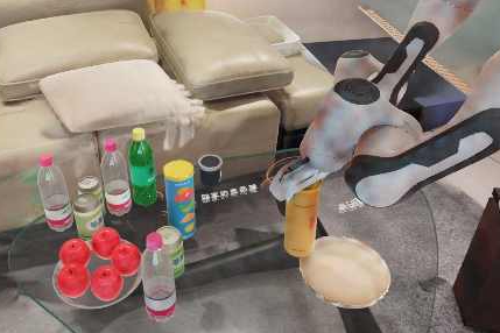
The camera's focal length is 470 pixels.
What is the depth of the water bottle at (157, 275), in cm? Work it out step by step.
Actual size ≈ 6.0 cm
Edges: (142, 278), (173, 274)
Size in the image = √((173 - 142)² + (278 - 274)²) = 31 px
Distance = focal length · actual size / size in the image = 470 · 6.0 / 31 = 91.0 cm
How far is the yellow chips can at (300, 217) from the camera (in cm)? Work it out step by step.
Actual size ≈ 6.5 cm
Edges: (285, 215), (316, 219)
Size in the image = √((316 - 285)² + (219 - 215)²) = 31 px
Distance = focal length · actual size / size in the image = 470 · 6.5 / 31 = 98.5 cm
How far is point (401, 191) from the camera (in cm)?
70.8
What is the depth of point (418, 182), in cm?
69.2
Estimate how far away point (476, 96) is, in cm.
62.7
